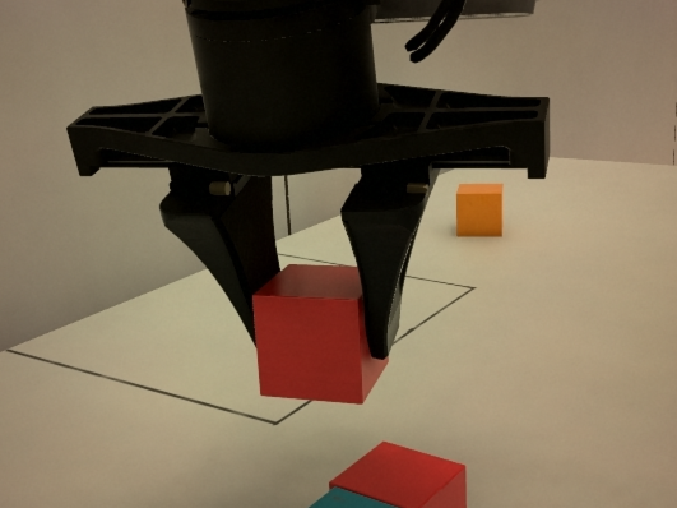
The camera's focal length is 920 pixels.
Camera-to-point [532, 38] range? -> About 123.1 cm
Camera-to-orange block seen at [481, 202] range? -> About 80.7 cm
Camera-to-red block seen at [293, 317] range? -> About 32.6 cm
